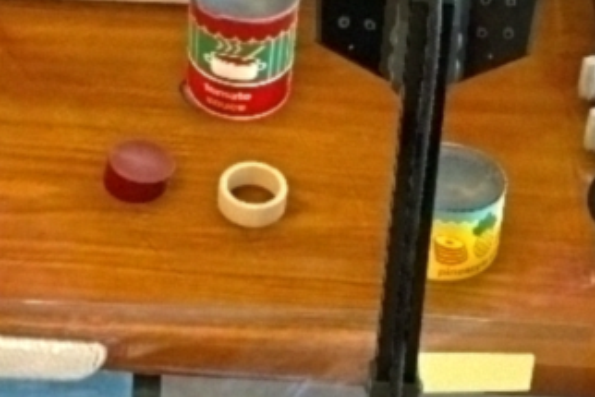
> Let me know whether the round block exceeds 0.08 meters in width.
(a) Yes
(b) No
(b) No
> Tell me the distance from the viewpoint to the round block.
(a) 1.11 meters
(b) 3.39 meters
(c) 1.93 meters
(c) 1.93 meters
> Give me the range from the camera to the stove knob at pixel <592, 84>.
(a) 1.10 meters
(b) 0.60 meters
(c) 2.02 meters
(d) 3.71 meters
(c) 2.02 meters
